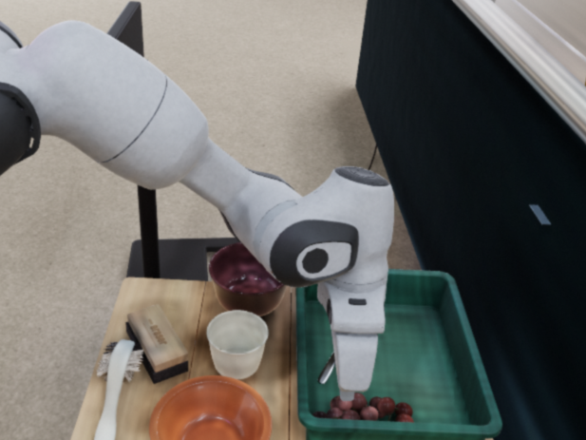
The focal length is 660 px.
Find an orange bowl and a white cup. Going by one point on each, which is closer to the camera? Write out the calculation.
Orange bowl: at (217, 420), depth ≈ 94.5 cm
White cup: at (245, 338), depth ≈ 106.2 cm
Comparison: 94.5 < 106.2
Answer: orange bowl
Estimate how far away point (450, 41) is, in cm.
179.9
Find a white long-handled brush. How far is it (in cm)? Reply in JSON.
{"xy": [104, 436], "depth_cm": 89.7}
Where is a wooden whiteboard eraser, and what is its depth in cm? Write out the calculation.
Position in the image: (146, 331)
Opposite edges: (143, 350), (176, 332)
Apparent size = √((176 - 143)² + (350 - 332)²) = 38 px
True size ≈ 5.7 cm
Distance from the camera = focal length · true size / apparent size = 660 · 5.7 / 38 = 99.0 cm
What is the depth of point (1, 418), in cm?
147.0
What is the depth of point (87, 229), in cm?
208.8
